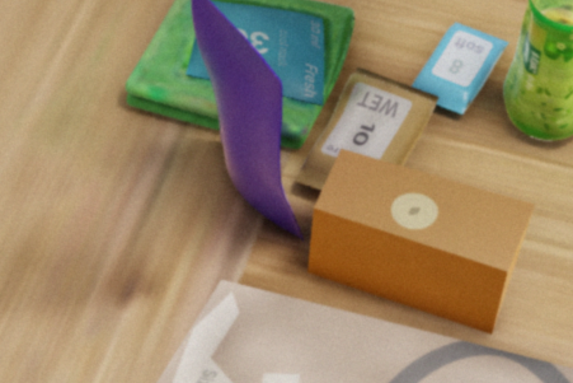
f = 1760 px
Grasp planning: width of the small orange box at (389, 236)?
a: 0.10 meters
b: 0.29 meters
c: 0.17 meters
d: 0.06 meters
a
How long is the small orange box at (389, 236) at its longest point?
a: 0.07 meters
b: 0.10 meters
c: 0.22 meters
d: 0.15 meters
d
I'd like the distance from the camera to the green plastic bottle at (571, 24).
a: 2.65 meters
b: 5.39 meters
c: 1.30 meters
c
What's the straight distance from the light blue pack at (474, 60) over to the green plastic bottle at (571, 24)?
a: 0.15 meters
b: 0.09 meters
c: 0.25 meters
a
